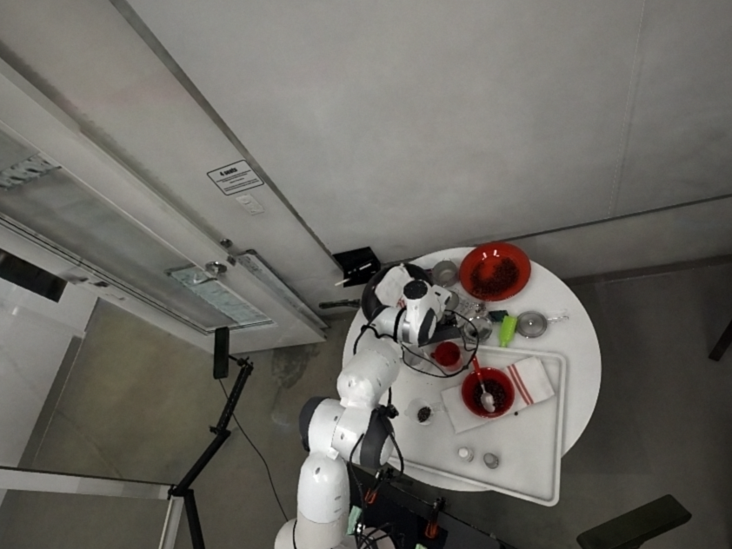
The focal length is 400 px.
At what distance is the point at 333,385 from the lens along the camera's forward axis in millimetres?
2403

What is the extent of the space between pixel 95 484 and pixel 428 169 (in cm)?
219.6

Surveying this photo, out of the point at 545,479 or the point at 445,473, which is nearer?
the point at 545,479

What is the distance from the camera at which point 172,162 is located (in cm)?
145.4

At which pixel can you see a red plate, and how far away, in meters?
[489, 253], 1.619 meters

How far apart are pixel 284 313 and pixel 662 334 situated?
185.8 centimetres

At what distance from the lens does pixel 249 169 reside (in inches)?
58.36

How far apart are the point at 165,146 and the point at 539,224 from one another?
4.946 feet

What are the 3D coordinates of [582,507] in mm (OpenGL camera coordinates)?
(899, -978, -1698)

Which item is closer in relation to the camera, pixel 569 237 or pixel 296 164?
pixel 296 164

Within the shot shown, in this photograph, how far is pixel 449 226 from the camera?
1.75 m

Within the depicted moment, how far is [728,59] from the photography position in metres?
1.13

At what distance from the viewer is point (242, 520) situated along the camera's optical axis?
2188mm

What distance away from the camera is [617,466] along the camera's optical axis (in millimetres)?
1727

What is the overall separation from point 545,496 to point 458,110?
1.17 m

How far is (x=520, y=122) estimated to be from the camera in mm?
1297

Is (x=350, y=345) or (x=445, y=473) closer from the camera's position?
(x=445, y=473)

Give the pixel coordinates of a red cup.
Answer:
[453, 357]

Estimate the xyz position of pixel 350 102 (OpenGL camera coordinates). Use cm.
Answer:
(-5.0, 52.9, -123.6)
